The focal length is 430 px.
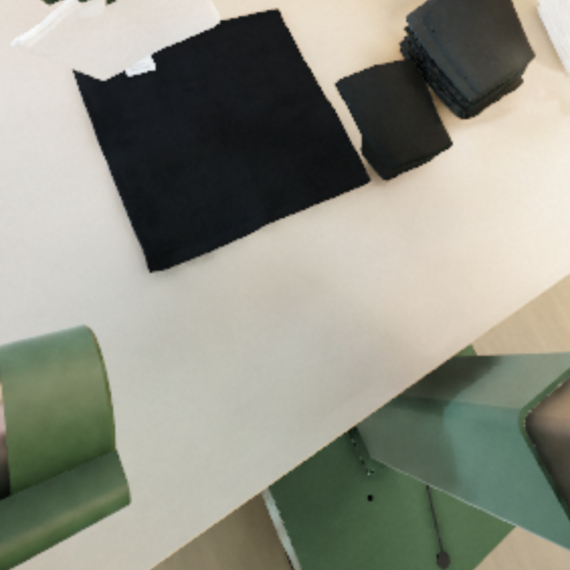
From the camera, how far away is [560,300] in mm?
1499

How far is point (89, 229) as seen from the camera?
0.509 metres

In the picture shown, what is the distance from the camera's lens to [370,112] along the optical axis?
0.594 m

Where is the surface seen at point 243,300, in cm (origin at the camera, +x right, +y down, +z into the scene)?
(-4.1, -0.4, 53.3)

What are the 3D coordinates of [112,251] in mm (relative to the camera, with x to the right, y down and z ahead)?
(-187, -58, 511)

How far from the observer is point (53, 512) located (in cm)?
18.4

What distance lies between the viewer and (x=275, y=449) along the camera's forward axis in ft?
1.711

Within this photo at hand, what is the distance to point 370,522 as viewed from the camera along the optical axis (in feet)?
3.172

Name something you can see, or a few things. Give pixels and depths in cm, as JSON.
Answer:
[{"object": "folded black towel", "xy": [471, 17], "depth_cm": 55.0}]

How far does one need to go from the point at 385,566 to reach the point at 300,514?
0.189 m

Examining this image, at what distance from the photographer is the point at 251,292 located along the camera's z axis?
53.6 centimetres

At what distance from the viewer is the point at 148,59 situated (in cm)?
53.7

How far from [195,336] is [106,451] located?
0.317 meters
